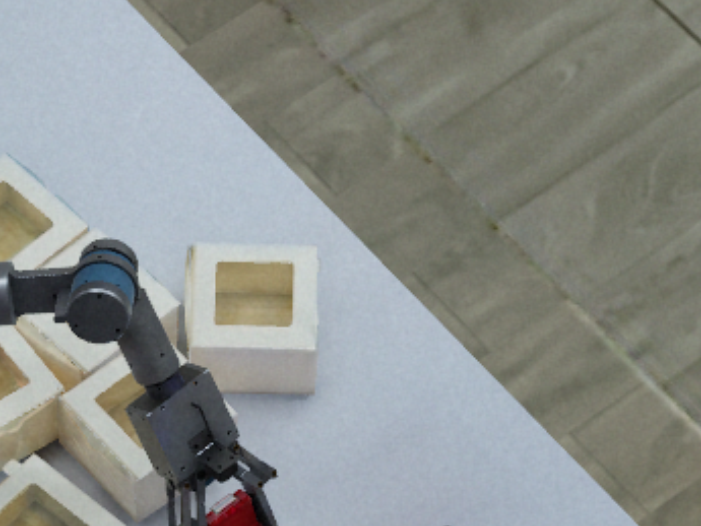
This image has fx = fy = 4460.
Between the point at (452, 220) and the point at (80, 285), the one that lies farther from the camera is the point at (452, 220).
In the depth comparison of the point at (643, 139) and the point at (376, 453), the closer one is the point at (376, 453).
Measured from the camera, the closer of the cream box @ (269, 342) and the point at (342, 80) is the cream box @ (269, 342).
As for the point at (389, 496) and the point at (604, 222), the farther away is the point at (604, 222).
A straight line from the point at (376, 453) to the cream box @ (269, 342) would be 0.5 ft long.
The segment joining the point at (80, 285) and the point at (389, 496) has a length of 1.9 ft.
